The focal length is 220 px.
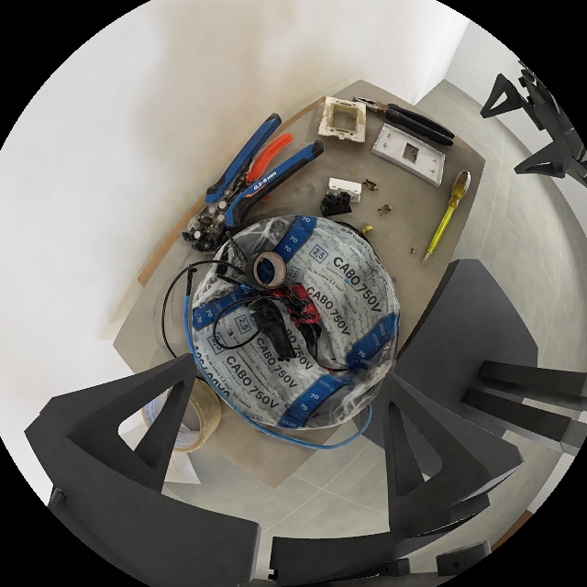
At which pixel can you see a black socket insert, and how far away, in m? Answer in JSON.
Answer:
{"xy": [337, 204], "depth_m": 0.258}

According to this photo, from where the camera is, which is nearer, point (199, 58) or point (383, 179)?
point (199, 58)

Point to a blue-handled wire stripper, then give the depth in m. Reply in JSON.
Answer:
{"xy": [232, 203], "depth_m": 0.257}

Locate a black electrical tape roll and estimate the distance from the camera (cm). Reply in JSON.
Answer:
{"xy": [279, 279], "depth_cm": 23.7}

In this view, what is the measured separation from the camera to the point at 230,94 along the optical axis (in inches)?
7.76

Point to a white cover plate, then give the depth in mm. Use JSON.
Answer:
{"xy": [433, 160], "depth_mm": 289}

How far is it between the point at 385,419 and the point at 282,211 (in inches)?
10.26

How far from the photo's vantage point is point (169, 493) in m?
0.65

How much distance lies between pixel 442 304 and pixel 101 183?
69.7cm

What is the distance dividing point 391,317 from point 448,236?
17.7cm

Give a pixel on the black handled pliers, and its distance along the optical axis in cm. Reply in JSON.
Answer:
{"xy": [413, 122], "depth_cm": 28.0}

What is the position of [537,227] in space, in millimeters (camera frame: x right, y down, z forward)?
(1574, -430, 785)

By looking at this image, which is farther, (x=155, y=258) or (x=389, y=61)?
(x=389, y=61)

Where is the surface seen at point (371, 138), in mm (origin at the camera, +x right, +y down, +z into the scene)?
(131, -258, 298)

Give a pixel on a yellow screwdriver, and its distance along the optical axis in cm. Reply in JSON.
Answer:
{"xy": [456, 197], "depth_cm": 26.4}

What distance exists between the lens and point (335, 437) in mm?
688

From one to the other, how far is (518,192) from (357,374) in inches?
66.32

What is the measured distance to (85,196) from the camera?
14.0cm

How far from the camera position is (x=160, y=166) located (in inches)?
8.01

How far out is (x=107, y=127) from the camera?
0.367ft

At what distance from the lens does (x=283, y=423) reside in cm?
21.5

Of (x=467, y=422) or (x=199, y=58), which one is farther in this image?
(x=199, y=58)

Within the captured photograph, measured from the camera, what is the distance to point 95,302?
0.23 m
